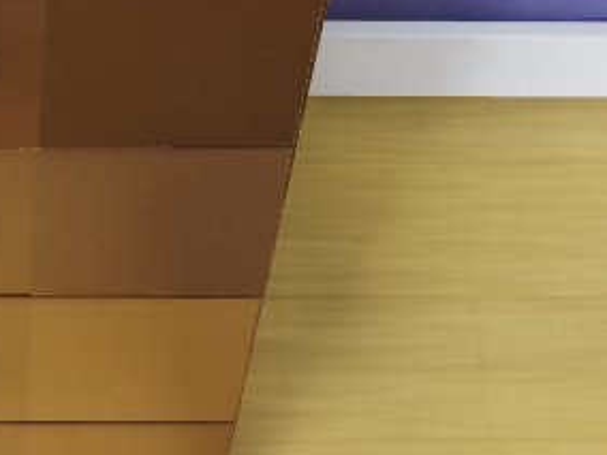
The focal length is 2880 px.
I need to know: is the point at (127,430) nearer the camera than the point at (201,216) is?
No
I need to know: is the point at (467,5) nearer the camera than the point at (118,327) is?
No
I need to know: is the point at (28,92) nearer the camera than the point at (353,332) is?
Yes
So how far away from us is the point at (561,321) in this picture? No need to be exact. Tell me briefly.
About 2.2 m.
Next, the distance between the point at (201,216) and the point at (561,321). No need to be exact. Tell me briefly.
Estimated: 0.7 m.
